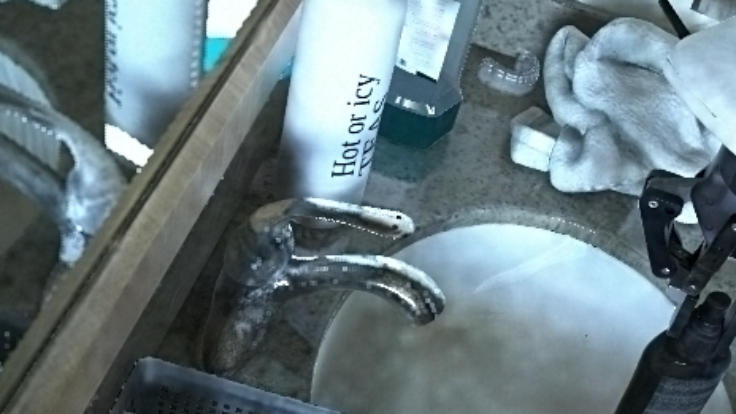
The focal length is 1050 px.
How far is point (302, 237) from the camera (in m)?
0.861
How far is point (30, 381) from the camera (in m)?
0.542
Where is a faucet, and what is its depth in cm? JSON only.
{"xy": [237, 318], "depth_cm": 76.3}
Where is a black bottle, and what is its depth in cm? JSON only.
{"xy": [668, 400], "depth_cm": 66.3}
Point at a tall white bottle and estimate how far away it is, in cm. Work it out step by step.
Location: (327, 83)
Endpoints: (295, 56), (392, 72)
Size in the image = √((392 − 295)² + (72 − 56)²) = 98 px
Real size ≈ 7.1 cm
Distance from the camera = focal length × real size / size in the image = 1050 × 7.1 / 98 = 76.1 cm
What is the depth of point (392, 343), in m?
0.977
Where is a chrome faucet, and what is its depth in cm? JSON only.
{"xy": [256, 264], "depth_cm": 74.1}
